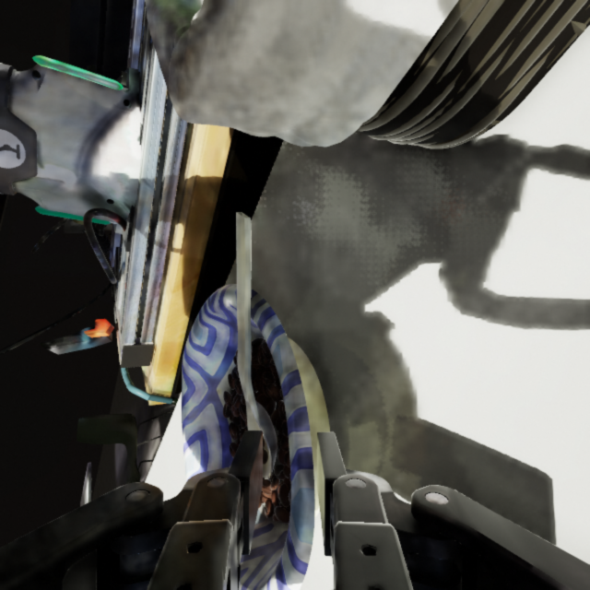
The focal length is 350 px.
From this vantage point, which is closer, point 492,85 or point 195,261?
point 492,85

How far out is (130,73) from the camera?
1.192 feet

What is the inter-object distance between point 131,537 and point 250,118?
0.314 feet

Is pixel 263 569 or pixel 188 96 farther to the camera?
pixel 263 569

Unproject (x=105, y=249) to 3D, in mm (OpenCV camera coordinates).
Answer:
(-300, -72, 562)

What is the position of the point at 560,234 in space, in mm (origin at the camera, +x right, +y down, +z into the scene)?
(68, -15, 90)

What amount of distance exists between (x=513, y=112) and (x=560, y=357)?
69 millimetres

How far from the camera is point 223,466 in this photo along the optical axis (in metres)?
0.22

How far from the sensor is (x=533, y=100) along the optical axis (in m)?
0.10

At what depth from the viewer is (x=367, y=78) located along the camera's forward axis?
71mm

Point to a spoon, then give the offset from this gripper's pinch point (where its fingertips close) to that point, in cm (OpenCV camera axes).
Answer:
(243, 284), offset (-1.9, -6.7, 0.9)

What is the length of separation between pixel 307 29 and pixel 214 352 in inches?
7.65

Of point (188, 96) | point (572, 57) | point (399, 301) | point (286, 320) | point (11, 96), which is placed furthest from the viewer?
point (11, 96)

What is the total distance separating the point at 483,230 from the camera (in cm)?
10.7

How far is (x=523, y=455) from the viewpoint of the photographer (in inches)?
3.75

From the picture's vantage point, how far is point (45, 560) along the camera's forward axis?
65 millimetres

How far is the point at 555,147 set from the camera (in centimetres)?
9.2

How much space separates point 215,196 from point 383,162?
26.7 centimetres
